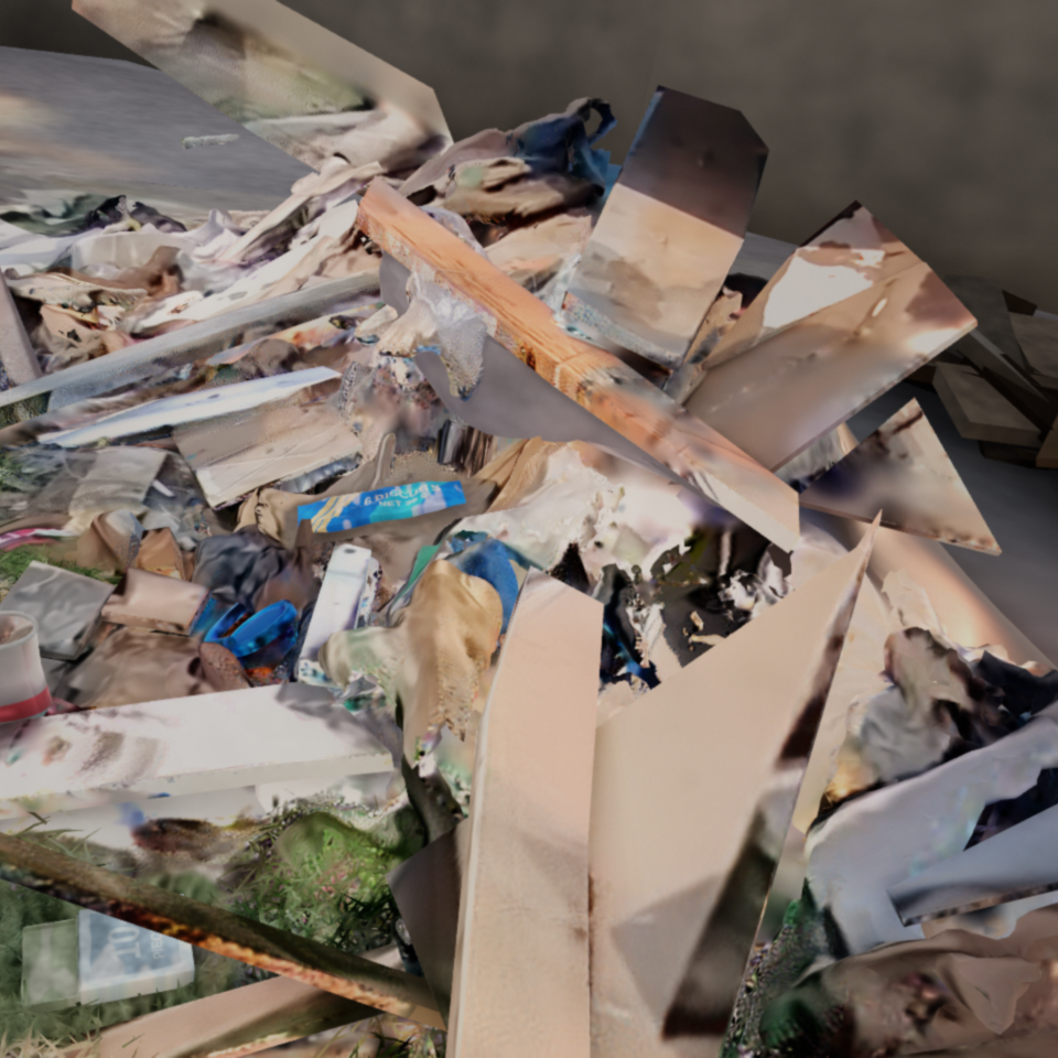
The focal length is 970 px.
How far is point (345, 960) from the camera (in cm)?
52.9
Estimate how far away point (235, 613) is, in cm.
81.7
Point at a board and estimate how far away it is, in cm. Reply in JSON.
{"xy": [916, 472], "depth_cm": 86.2}
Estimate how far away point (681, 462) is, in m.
0.79
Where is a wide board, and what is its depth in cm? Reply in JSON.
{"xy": [657, 214], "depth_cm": 97.0}
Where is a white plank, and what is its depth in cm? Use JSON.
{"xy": [315, 744], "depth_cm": 64.8}
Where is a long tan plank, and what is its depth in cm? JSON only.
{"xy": [533, 826], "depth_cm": 54.1}
